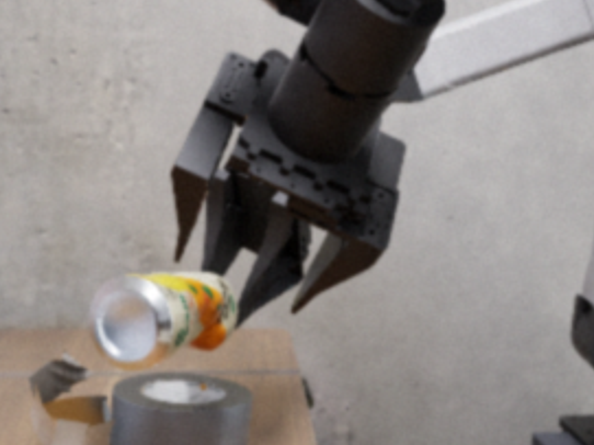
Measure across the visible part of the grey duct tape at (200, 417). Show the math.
Physical span ≈ 19.5 cm
Opposite edges: (33, 404), (249, 422)
Span in pixels = √((249 - 33)² + (422 - 404)²) = 217 px
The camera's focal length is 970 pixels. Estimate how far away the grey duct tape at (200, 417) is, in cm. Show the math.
Distance = focal length × physical span / span in pixels = 970 × 19.5 / 217 = 87.2 cm
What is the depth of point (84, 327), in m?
1.384
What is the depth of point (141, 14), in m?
1.346
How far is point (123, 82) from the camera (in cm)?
135.4
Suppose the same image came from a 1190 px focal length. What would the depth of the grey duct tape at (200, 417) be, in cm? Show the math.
Distance = focal length × physical span / span in pixels = 1190 × 19.5 / 217 = 106.9 cm
